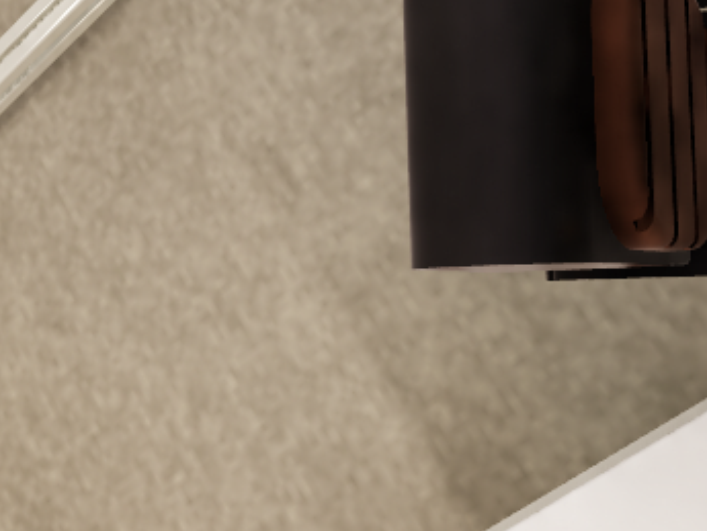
- Tell me the distance between the camera and the point at 443,50. Reply in plain English.
- It's 4.8cm away.
- Tell me the distance between the camera and the point at 539,292. Reply in plain English.
- It's 78.0cm away.
- Tell me the distance between the camera and the point at 402,271. Reply in plain English.
- It's 82.9cm away.
